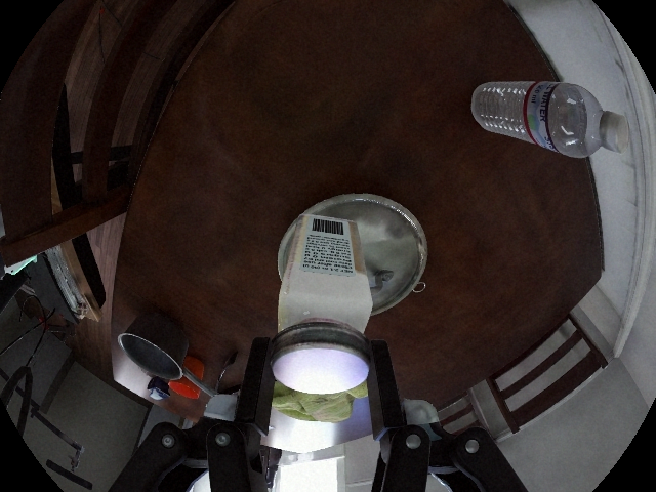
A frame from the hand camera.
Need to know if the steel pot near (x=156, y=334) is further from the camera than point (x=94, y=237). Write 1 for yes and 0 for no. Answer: 0
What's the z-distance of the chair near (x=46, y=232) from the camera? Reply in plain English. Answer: I'd estimate 0.169 metres.
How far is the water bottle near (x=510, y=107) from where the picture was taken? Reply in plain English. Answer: 0.163 metres, roughly.
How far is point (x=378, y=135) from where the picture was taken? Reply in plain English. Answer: Its depth is about 0.264 metres.
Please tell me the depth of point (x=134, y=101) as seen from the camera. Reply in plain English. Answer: Close to 0.796 metres.
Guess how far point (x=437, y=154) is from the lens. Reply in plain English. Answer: 0.273 metres or so.
